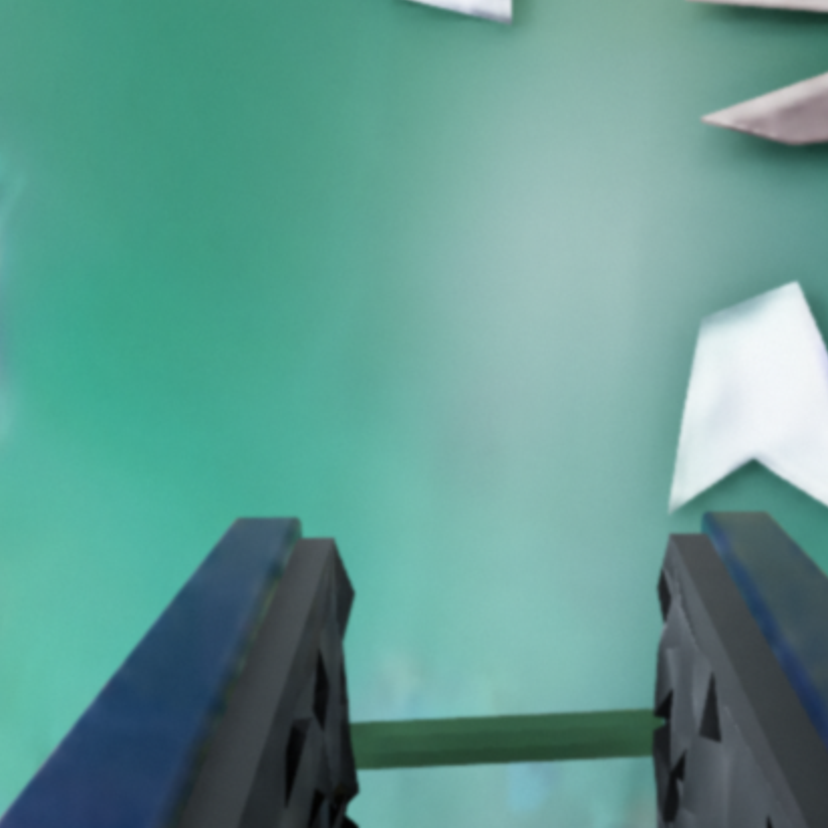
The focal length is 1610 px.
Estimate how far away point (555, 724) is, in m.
0.089
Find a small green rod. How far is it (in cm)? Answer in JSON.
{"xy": [373, 738], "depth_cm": 8.9}
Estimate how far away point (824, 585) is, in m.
0.074
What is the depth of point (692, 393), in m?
0.163
